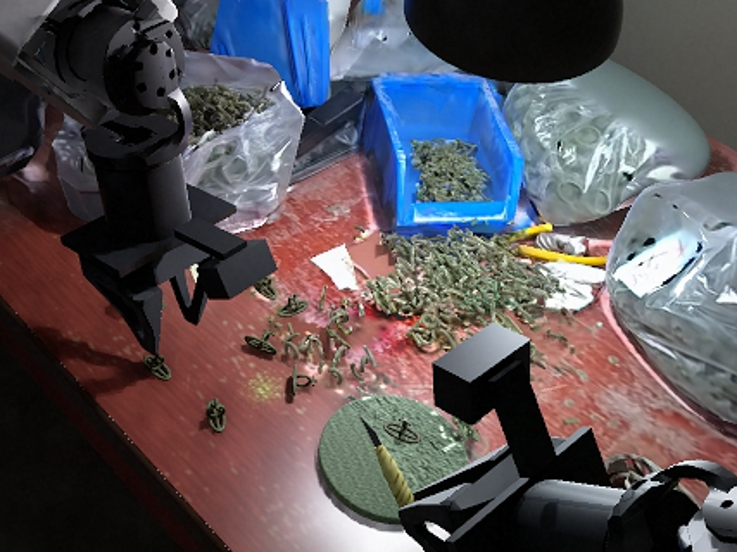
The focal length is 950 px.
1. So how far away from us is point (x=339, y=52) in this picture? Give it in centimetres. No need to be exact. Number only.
104
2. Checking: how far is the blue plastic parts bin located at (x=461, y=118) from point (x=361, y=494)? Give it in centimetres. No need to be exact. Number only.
48
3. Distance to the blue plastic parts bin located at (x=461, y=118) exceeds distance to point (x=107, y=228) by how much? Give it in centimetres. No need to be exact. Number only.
37
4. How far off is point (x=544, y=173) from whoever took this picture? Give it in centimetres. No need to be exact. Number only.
90
